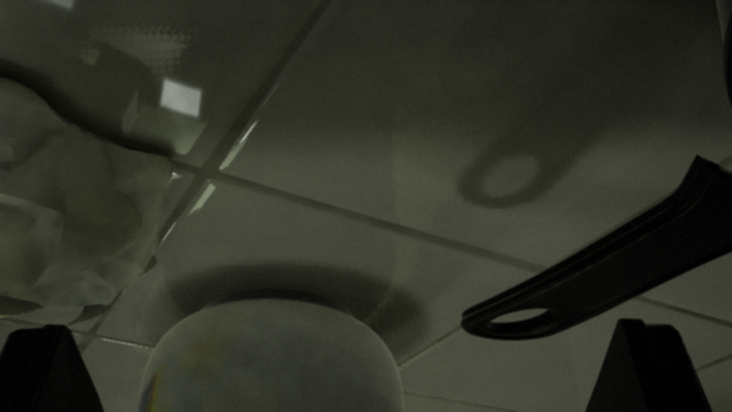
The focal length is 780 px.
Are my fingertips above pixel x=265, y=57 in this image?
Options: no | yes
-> no
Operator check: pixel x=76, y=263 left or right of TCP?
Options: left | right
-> left
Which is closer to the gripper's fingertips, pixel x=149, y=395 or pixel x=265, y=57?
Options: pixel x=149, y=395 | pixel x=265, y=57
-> pixel x=265, y=57
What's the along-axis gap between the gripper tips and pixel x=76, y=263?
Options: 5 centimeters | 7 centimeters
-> 5 centimeters
